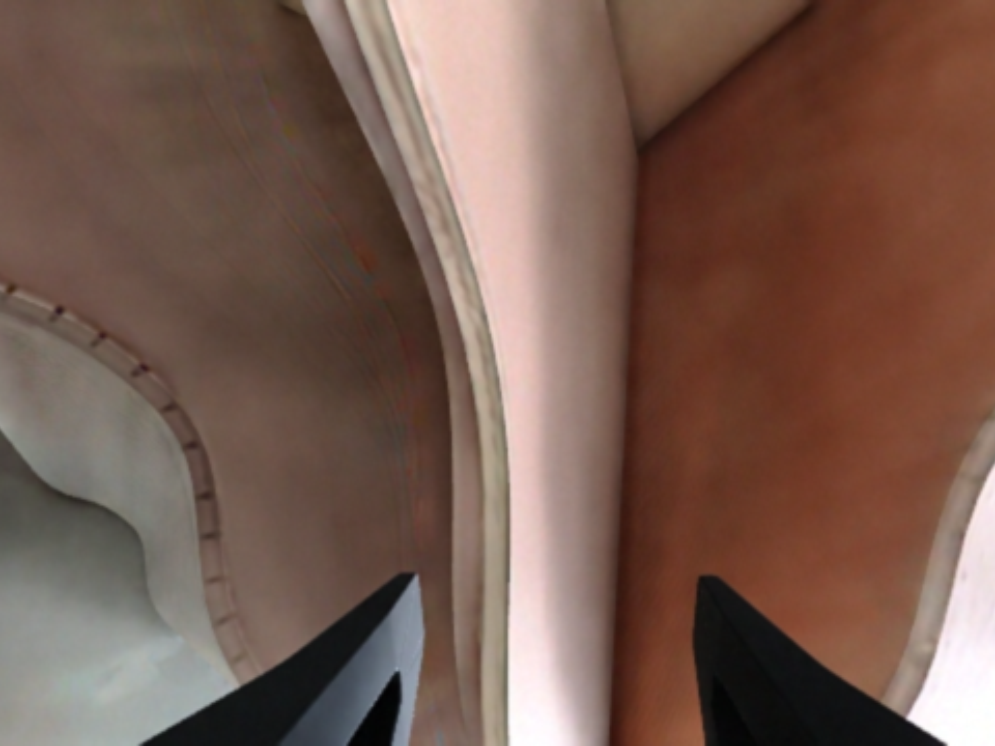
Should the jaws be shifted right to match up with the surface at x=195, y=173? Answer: nope
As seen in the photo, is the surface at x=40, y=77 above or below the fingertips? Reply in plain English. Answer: The surface at x=40, y=77 appears above the fingertips in the photo.
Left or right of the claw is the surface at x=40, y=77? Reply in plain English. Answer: That's left.
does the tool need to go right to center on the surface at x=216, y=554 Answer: nope
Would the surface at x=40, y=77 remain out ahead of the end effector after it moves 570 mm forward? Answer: nope
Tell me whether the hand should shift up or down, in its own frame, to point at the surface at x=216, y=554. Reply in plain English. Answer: Go down.
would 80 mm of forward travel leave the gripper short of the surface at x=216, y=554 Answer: yep
